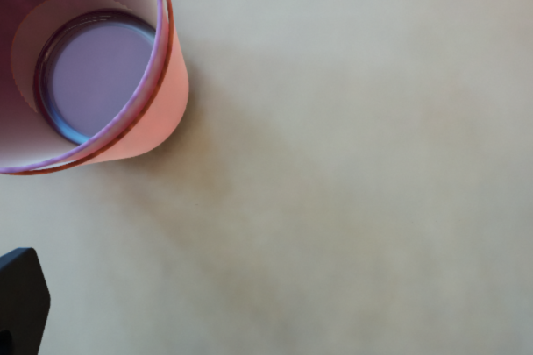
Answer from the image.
Figure out the distance from the fingertips to the red plastic cup at (146,134). (Unit: cm) Leave out the unit.
Answer:
9.9
how far do the fingers have to go forward to get to pixel (270,307)
(Unit: cm) Leave out the unit.
Answer:
8.7
Operator question: is pixel (270,307) on the right of the gripper? Answer yes or no.
Answer:
no
